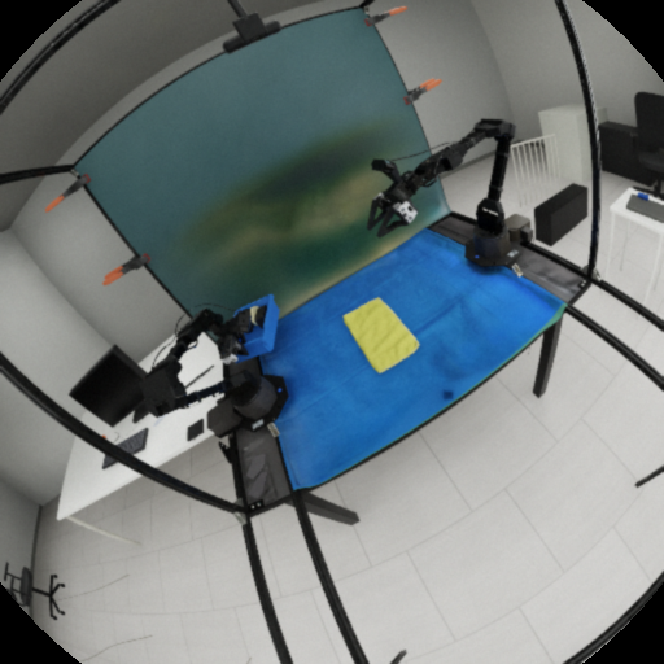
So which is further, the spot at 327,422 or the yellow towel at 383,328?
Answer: The yellow towel at 383,328
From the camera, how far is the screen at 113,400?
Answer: About 1.126 metres
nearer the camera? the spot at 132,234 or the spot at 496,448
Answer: The spot at 132,234
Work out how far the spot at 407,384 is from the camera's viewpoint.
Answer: About 0.708 metres
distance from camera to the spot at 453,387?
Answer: About 0.641 metres
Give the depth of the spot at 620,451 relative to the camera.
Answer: About 0.722 metres
